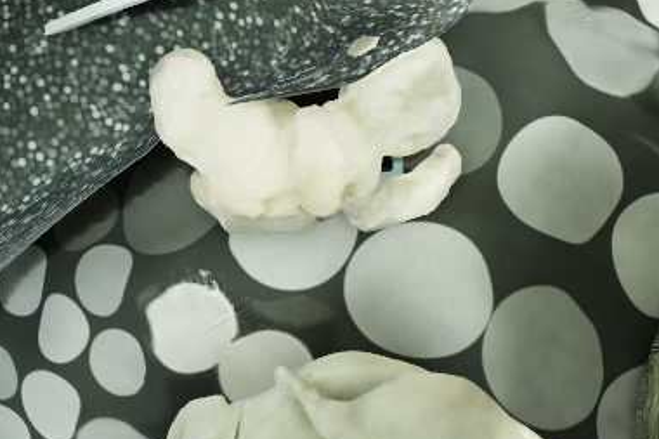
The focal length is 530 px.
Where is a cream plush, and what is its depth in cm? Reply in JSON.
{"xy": [342, 153], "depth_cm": 24.4}
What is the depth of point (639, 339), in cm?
28.0
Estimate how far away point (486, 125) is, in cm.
30.5
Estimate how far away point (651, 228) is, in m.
0.284
